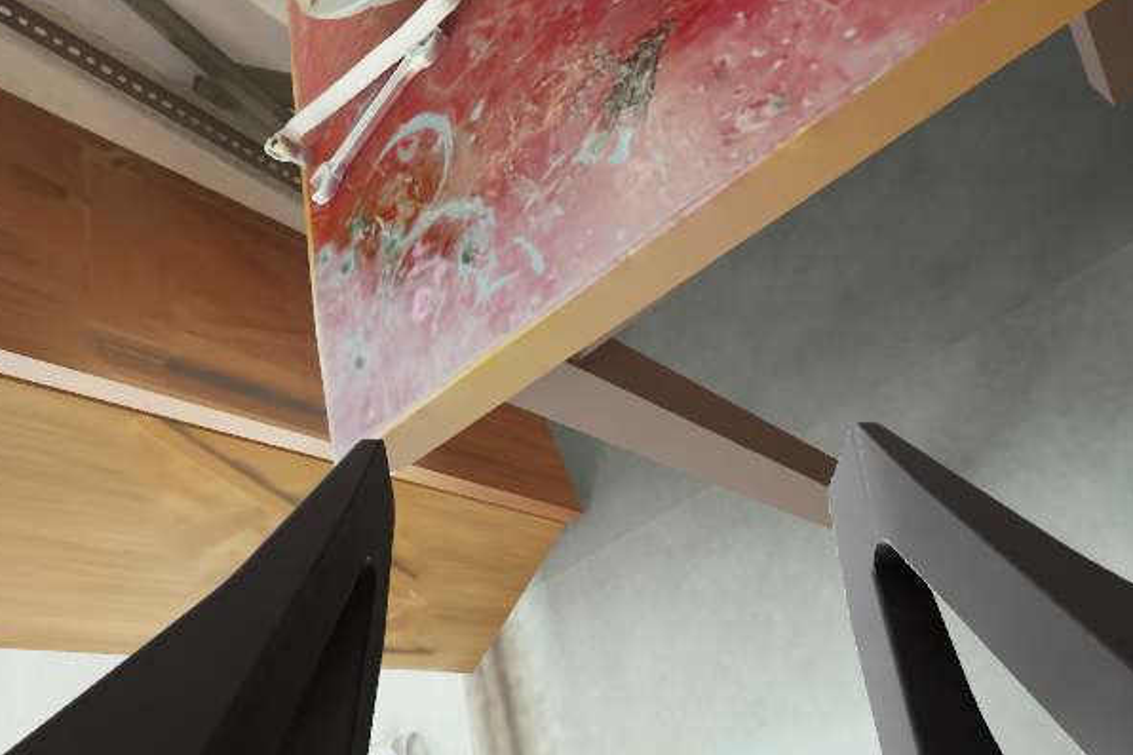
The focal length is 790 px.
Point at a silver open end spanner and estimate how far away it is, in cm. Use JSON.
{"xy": [379, 107], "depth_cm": 51.0}
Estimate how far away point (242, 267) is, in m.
1.095
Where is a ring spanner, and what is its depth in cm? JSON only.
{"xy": [369, 71], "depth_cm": 52.8}
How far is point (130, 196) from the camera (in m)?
1.020
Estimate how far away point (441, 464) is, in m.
1.134
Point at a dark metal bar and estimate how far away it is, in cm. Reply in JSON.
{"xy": [225, 75], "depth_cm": 114.8}
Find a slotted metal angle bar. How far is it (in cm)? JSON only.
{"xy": [213, 116], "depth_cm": 121.1}
